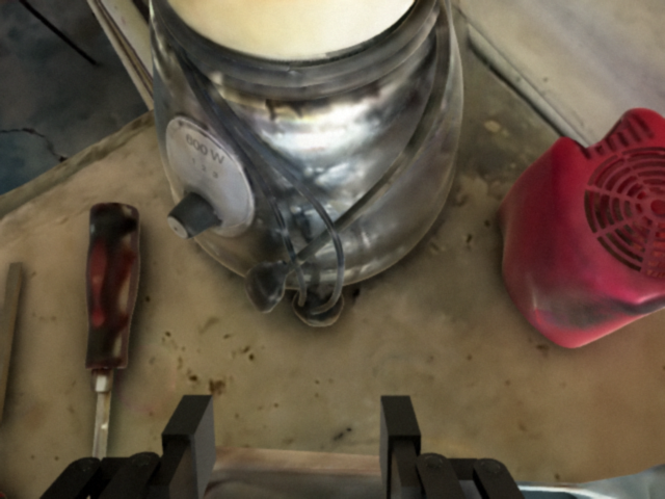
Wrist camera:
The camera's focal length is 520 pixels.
A straight line from the long screwdriver at column 118, row 257 to the red plastic motor cover at column 602, row 288 would be 264 mm long.
The depth of the red plastic motor cover at column 602, row 288 is 233 mm.
The long screwdriver at column 118, row 257 is at a depth of 317 mm.
